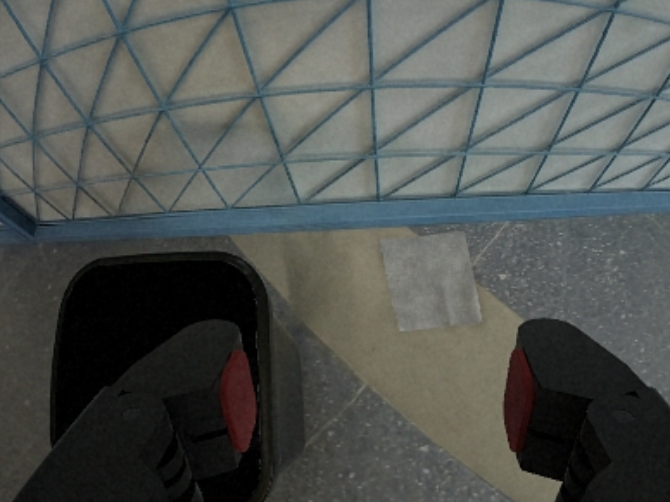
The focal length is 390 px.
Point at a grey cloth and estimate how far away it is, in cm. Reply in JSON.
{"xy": [422, 301], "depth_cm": 52.1}
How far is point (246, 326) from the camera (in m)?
0.456
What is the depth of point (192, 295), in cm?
35.9
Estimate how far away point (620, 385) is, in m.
0.099
